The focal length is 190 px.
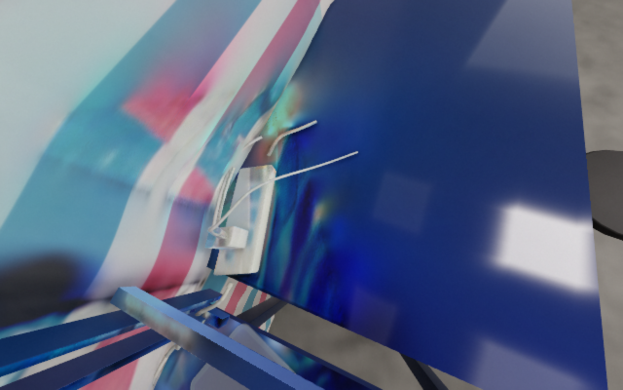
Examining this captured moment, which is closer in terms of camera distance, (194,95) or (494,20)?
(194,95)

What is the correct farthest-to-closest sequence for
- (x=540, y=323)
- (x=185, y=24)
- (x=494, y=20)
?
(x=494, y=20) > (x=540, y=323) > (x=185, y=24)

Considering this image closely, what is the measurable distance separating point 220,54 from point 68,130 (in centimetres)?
22.0

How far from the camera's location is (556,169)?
335mm

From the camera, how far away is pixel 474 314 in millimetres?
283

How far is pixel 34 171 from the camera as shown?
0.522ft

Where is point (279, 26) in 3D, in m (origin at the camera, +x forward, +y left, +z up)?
(0.400, 0.068, 0.362)

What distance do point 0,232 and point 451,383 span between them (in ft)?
4.376

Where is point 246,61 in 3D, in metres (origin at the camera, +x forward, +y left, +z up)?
(0.349, 0.122, 0.250)

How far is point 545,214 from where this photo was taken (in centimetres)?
31.4

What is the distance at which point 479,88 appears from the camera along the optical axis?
0.413 m

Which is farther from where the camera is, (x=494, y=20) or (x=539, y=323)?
(x=494, y=20)

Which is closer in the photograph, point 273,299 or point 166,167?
point 166,167

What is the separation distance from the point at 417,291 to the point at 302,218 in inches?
9.05

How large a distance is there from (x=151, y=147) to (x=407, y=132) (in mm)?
455

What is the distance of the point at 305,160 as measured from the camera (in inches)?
16.31

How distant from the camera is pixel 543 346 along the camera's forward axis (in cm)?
26.0

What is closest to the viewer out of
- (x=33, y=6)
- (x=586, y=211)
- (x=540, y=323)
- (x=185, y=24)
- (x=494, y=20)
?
(x=33, y=6)

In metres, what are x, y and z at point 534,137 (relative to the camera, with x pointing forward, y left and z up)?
(0.359, -0.432, 0.110)

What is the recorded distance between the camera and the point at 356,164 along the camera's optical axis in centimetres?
39.3

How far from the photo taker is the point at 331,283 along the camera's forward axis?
325 mm

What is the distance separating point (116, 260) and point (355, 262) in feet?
1.082

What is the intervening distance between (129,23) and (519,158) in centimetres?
61.2
